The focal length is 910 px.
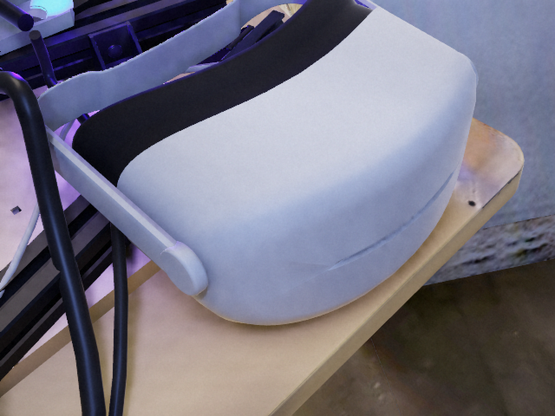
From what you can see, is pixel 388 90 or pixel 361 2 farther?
pixel 361 2

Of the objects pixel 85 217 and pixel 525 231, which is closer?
pixel 85 217

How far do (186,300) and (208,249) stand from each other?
0.254 ft

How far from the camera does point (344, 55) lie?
427 mm

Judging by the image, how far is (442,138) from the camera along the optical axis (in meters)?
0.41

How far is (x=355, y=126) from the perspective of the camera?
0.39 m

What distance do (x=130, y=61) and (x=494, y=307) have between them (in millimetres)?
998

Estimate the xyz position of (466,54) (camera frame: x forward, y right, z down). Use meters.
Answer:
(1.048, 0.217, -0.177)

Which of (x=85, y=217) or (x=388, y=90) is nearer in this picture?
(x=388, y=90)

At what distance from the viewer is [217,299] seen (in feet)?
1.31

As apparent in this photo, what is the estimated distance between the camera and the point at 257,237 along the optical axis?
0.37 m

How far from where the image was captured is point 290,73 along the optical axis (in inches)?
16.62

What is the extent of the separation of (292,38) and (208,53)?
0.08 m

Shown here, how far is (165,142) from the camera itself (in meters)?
0.40

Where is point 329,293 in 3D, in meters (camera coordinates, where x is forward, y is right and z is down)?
(0.418, 0.024, 0.039)

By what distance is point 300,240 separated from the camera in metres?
0.38

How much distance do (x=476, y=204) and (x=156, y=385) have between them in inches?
7.73
